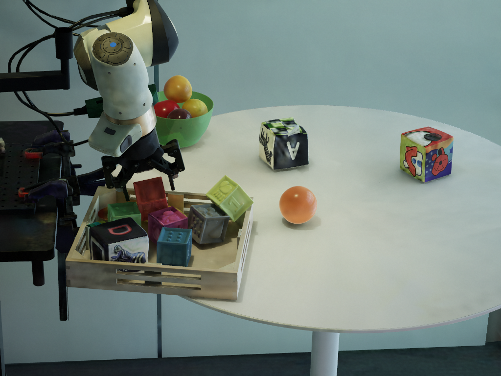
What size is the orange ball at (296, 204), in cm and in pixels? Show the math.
Physical span ≈ 7.2 cm
Edge pixels: (278, 204), (316, 204)
Span in the image = 316 - 278 = 38 px
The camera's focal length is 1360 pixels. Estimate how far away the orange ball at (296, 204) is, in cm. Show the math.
Distance = focal length · physical span / span in the image = 1360 · 7.2 / 38 = 257.7 cm
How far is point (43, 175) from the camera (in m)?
2.83
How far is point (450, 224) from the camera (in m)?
2.61
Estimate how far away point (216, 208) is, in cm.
251.9
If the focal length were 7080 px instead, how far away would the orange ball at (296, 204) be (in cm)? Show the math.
Distance = focal length · physical span / span in the image = 7080 · 7.2 / 38 = 1341.5 cm
